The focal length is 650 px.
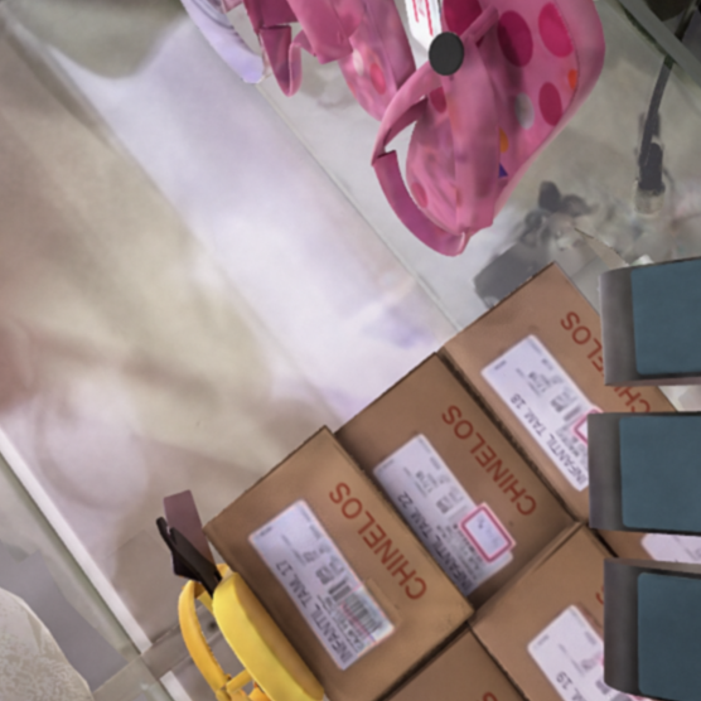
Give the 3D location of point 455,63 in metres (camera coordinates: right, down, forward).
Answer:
(0.030, -0.082, 0.186)

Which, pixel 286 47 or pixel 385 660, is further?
pixel 286 47

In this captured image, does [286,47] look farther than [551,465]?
Yes

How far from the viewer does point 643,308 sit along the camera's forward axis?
5.13 inches

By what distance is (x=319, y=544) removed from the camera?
0.838 ft

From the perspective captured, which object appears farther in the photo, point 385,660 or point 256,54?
point 256,54

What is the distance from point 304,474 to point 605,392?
0.132m

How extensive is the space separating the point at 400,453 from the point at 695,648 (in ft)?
0.524

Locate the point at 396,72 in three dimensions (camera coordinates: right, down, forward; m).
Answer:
(0.019, -0.114, 0.269)

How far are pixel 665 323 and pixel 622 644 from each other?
2.54 inches

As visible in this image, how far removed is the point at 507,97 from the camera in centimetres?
21.3

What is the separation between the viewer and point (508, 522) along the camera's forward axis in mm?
264

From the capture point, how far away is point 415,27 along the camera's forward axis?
0.240 meters

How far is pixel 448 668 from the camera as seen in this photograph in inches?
9.56

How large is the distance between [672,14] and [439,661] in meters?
0.405

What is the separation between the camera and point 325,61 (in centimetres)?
25.7

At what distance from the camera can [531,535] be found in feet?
0.861
